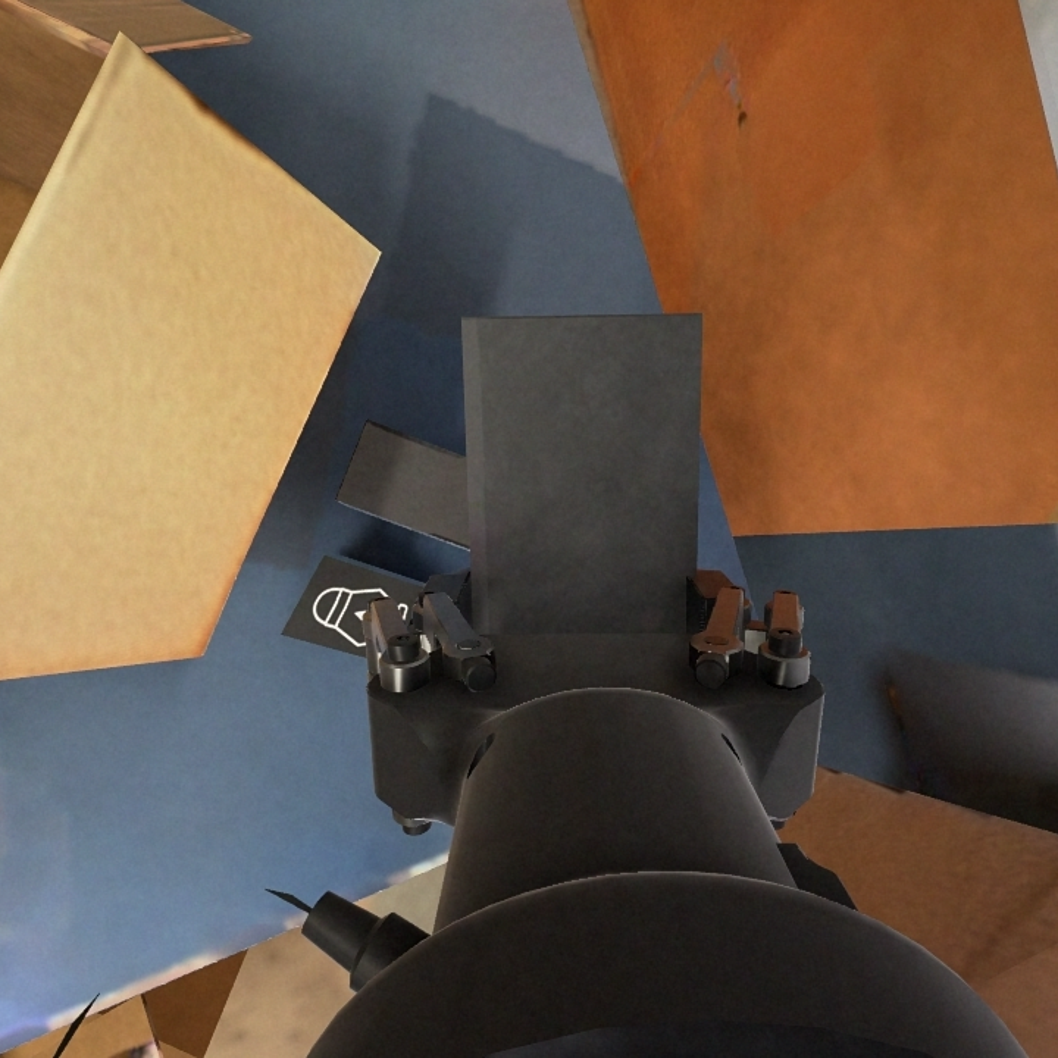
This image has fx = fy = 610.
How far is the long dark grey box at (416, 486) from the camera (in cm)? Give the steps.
Actual size ≈ 7.4 cm
Edges: (402, 525), (432, 443)
Apparent size = √((432 − 402)² + (525 − 443)²) = 87 px
Distance from the camera = focal length × actual size ÷ apparent size = 610 × 7.4 ÷ 87 = 51.9 cm
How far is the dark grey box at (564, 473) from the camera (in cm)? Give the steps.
Actual size ≈ 7.3 cm
Edges: (467, 475), (699, 472)
Apparent size = √((699 − 467)² + (475 − 472)²) = 232 px
Distance from the camera = focal length × actual size ÷ apparent size = 610 × 7.3 ÷ 232 = 19.2 cm
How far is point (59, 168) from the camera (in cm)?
29.1
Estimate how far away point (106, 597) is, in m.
0.32
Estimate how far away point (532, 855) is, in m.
0.07
